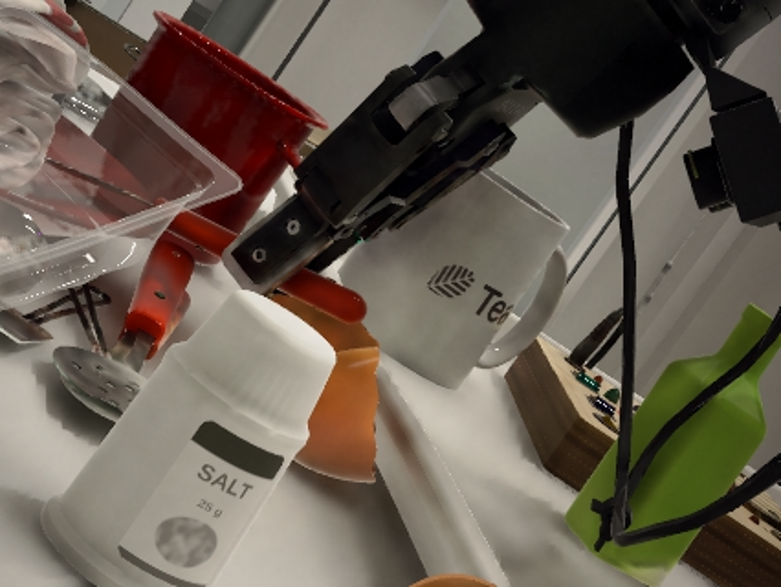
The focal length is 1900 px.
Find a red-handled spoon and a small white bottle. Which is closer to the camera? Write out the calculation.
Red-handled spoon: pixel (154, 288), depth ≈ 64.2 cm
Small white bottle: pixel (167, 496), depth ≈ 42.4 cm
Compare the depths: 42.4 < 64.2
Answer: small white bottle
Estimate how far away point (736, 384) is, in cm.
77.1
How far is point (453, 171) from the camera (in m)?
0.691
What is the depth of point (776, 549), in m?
0.885
